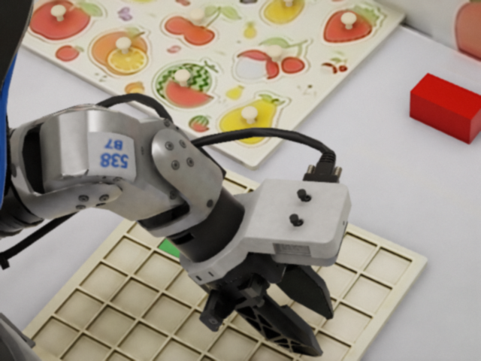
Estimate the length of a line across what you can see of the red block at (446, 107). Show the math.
Physical size ≈ 3.9 cm
Opposite edges: (437, 129), (457, 85)
Size in pixels = √((457 − 437)² + (129 − 85)²) = 48 px
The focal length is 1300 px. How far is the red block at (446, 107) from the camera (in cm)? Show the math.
Depth = focal length × physical size ÷ size in pixels = 1300 × 3.9 ÷ 48 = 105.6 cm
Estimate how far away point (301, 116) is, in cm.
105.7
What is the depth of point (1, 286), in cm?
97.3
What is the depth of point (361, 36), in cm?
111.4
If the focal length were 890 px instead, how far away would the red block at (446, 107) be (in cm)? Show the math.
Depth = focal length × physical size ÷ size in pixels = 890 × 3.9 ÷ 48 = 72.3 cm
